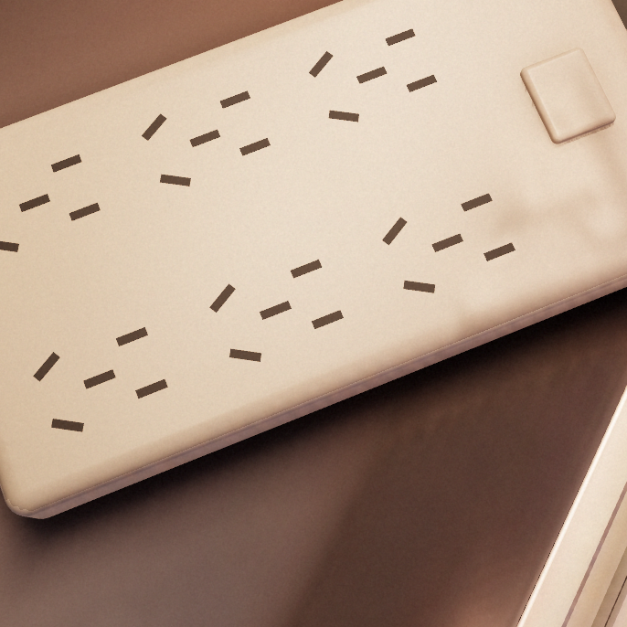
The white power strip at <462, 205> sits 26.6 cm from the camera.
The surface at <19, 58> sits 30.0 cm from the camera.
The surface at <274, 52> sits 27.3 cm from the camera.
The surface at <247, 147> sits 26.8 cm from the camera.
The surface at <416, 527> sits 27.9 cm from the camera.
The surface at <45, 281> sits 26.0 cm from the camera.
The range from the camera to the surface at <69, 127> is 26.7 cm.
